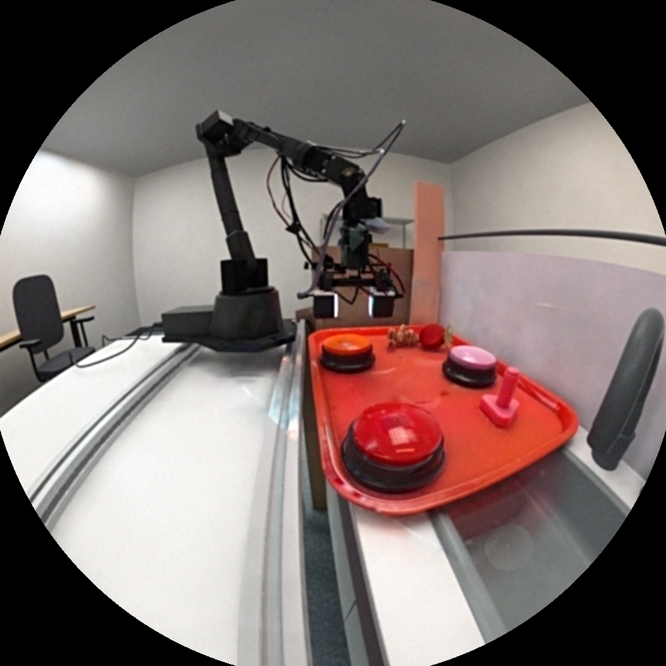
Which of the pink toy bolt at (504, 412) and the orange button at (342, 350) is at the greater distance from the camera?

The orange button.

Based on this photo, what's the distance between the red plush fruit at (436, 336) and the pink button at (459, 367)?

0.118 m.

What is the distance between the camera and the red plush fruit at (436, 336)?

0.397 m.

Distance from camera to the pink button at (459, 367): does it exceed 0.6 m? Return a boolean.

False

